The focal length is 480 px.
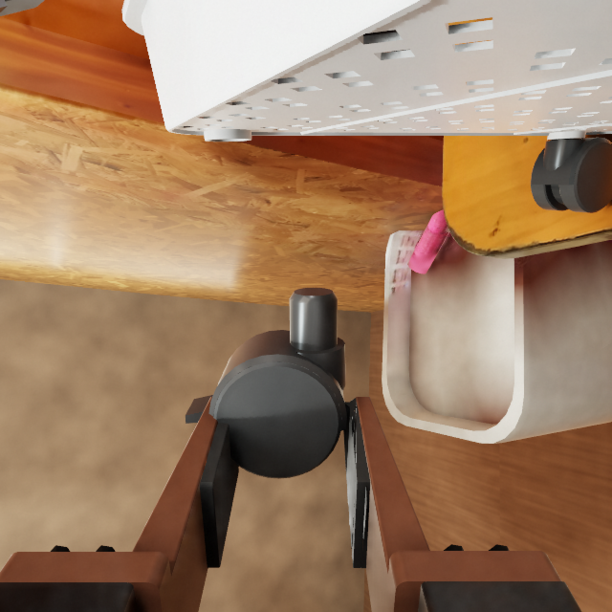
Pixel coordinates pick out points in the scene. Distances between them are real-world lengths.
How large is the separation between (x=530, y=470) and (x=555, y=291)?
0.60m

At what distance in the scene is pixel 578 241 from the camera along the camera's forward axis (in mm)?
269

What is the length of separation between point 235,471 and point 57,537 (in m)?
1.26

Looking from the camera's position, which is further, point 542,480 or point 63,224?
point 542,480

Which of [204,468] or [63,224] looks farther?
[63,224]

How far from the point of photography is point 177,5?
0.338 feet

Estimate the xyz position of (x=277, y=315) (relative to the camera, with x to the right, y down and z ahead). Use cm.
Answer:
(-8.4, 2.7, 143.8)

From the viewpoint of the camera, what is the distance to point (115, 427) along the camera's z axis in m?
1.22

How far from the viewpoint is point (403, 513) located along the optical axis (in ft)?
0.32

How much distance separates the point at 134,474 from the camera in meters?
1.23

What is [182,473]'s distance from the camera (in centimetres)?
11.0

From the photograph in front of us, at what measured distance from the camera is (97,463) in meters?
1.20

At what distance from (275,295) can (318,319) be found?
3.703 feet

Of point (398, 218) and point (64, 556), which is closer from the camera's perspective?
point (64, 556)

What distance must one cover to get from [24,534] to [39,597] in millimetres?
1305

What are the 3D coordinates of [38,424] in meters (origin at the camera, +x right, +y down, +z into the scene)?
(-0.637, 0.281, 1.151)

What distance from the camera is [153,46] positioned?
13.6 cm

